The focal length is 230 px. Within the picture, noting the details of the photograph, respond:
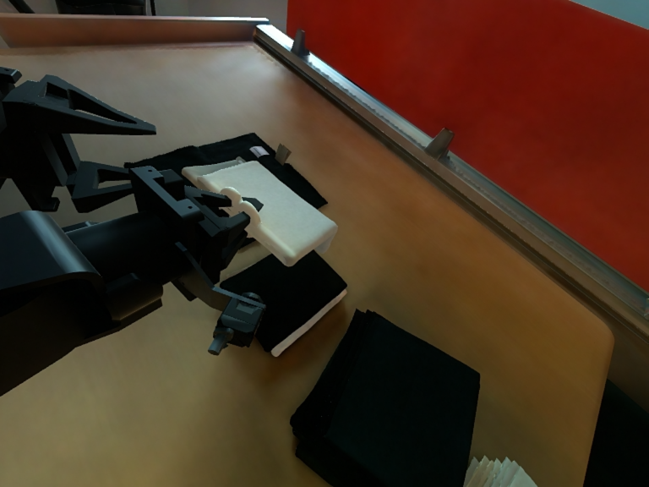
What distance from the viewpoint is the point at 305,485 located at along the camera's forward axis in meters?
0.276

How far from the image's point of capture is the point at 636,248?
1.527ft

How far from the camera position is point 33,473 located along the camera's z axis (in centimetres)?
24.1

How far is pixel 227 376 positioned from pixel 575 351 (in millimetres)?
652

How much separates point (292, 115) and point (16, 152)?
0.661 metres

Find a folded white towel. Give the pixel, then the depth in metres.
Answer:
[283, 227], 0.234 metres

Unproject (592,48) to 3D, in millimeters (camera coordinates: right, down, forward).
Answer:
(471, -342, 398)

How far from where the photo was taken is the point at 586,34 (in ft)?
1.299

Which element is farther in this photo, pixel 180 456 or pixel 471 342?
pixel 471 342

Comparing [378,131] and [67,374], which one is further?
[378,131]

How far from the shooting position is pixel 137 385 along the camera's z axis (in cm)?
29.6

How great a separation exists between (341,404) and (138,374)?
0.272 metres

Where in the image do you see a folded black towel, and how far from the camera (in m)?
(387, 398), 0.265 m

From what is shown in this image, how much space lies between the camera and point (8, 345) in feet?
0.353

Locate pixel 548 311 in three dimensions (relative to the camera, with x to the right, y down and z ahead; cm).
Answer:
(48.9, 14.8, 49.4)

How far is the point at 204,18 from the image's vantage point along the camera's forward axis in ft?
2.820

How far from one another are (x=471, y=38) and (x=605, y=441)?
924 mm

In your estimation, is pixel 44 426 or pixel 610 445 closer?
pixel 44 426

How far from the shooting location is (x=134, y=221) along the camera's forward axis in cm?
15.4
